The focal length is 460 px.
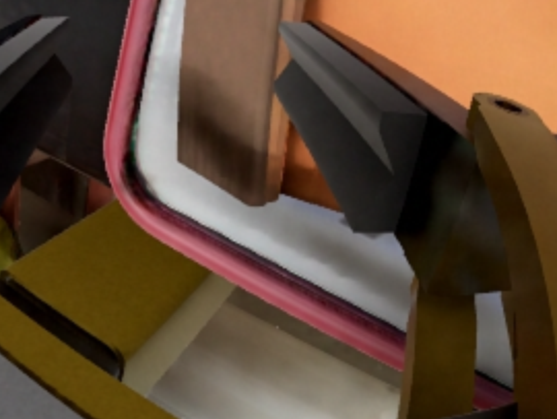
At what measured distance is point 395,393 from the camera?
3.890 feet

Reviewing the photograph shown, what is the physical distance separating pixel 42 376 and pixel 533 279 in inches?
14.15

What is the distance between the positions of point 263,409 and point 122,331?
74.2 centimetres

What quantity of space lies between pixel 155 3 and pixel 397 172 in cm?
16.0

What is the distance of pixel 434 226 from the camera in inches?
2.47

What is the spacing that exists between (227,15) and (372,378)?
1.218 m

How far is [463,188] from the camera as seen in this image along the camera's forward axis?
56 millimetres

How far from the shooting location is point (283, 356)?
1182 millimetres

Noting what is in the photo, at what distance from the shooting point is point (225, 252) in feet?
0.734

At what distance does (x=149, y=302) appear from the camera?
41.6cm

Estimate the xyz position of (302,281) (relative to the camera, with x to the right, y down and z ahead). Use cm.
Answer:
(1.2, 3.5, 22.6)

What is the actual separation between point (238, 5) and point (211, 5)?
0.015m

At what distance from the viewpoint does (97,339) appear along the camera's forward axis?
369 millimetres

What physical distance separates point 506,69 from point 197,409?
990 millimetres

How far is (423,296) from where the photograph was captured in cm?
6.4

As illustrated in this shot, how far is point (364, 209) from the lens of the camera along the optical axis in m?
0.071

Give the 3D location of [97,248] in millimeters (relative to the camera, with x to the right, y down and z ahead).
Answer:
(-186, 42, 453)

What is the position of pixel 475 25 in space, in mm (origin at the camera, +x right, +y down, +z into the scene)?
(65, -55, 131)
